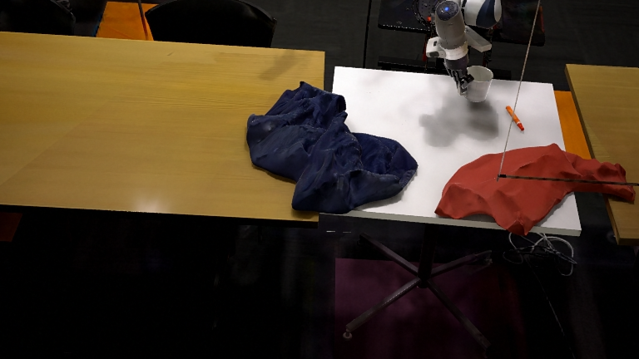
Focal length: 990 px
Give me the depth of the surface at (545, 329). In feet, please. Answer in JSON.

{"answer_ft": 11.5}

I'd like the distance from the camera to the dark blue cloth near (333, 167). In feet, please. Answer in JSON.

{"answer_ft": 9.5}

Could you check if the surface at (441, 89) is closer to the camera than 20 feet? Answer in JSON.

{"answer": true}

